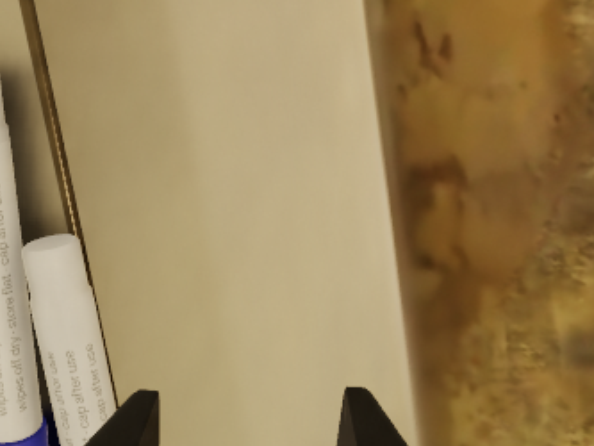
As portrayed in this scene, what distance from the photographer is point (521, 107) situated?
976 mm

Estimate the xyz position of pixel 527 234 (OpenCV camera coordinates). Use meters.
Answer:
(0.277, 0.013, 1.022)

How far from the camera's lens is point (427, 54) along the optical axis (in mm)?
986

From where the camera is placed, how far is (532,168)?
995 millimetres

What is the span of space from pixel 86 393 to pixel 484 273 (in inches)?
34.72

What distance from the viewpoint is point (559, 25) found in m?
0.94

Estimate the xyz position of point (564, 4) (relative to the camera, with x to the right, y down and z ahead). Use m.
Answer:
(0.297, -0.242, 0.928)

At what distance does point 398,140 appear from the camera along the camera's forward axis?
1027 mm

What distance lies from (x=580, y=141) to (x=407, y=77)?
0.21 meters

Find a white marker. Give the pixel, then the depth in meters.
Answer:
(54, 311), 0.210 meters

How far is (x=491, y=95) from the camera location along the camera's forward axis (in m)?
0.98

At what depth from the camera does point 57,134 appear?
0.692 feet

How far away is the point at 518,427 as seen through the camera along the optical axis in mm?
1105

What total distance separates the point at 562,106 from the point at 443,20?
0.17 m

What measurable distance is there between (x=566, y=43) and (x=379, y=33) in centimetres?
21.2
